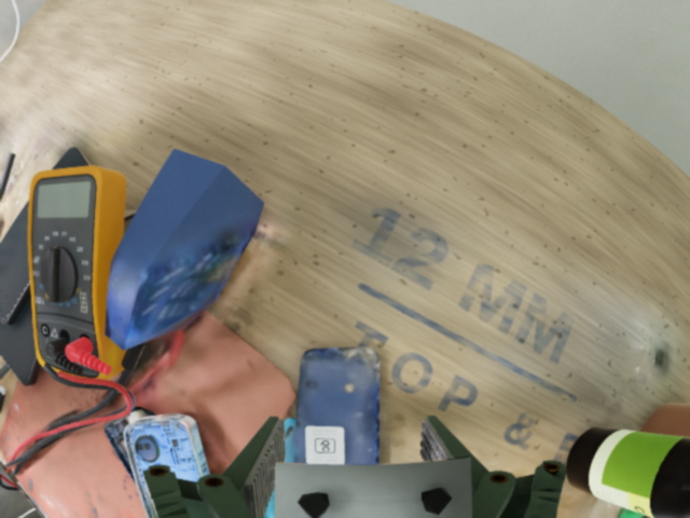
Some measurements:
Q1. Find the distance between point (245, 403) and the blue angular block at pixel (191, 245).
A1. around 4.3 in

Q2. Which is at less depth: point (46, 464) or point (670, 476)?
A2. point (670, 476)

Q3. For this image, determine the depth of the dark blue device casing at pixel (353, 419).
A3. around 8.3 in

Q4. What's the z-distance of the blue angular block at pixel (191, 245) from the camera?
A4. around 7.9 in

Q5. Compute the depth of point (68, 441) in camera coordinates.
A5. around 8.0 in

